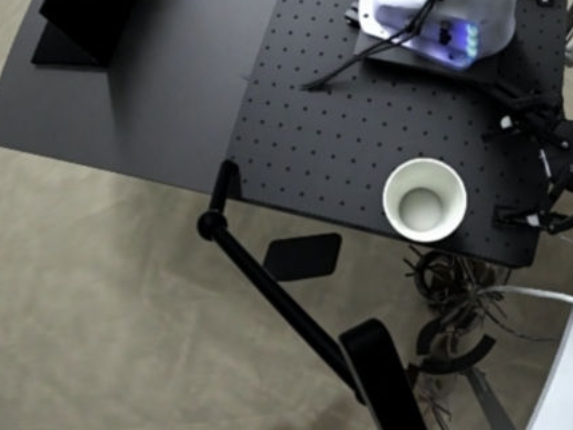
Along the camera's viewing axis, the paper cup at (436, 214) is 0.526 metres out.
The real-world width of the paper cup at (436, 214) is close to 0.092 metres.
